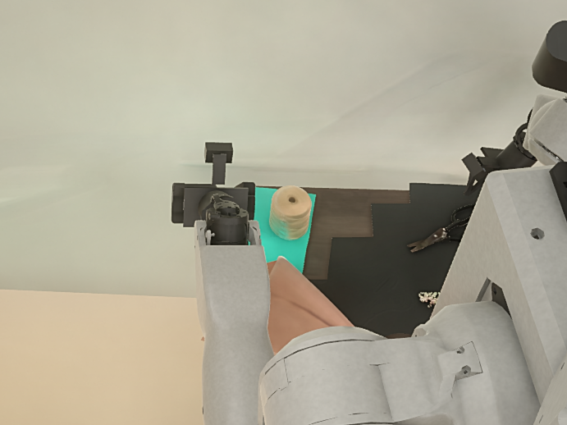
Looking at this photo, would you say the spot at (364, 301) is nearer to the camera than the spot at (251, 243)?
nope
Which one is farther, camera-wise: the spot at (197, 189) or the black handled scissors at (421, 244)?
the black handled scissors at (421, 244)
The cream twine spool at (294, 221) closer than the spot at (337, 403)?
nope
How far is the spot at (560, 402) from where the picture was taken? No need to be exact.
0.5 m
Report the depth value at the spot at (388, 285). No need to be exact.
1.5 m
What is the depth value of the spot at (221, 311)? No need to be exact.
1.1 m
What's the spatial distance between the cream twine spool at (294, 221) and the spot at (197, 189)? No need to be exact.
0.3 m
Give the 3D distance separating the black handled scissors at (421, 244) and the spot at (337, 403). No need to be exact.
1.0 m
